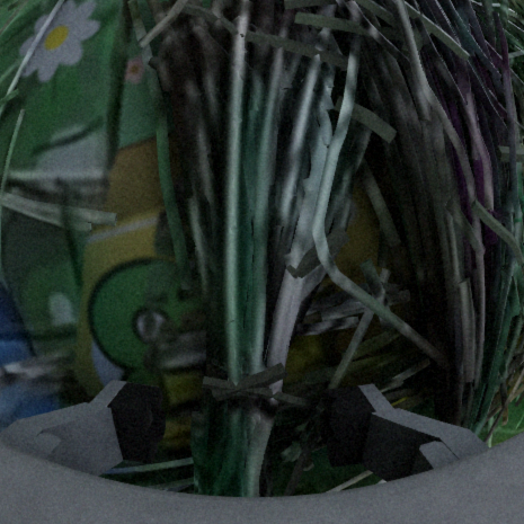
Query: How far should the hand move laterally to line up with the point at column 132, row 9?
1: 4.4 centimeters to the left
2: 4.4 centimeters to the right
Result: 1: 4.4 centimeters to the left
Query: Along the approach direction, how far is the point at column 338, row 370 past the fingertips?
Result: 0.6 centimeters.
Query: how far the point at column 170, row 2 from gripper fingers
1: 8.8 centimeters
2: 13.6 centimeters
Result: 2: 13.6 centimeters
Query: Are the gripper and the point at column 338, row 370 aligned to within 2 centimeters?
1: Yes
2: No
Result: 2: No
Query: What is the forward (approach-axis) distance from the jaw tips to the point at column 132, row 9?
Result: 1.1 centimeters.
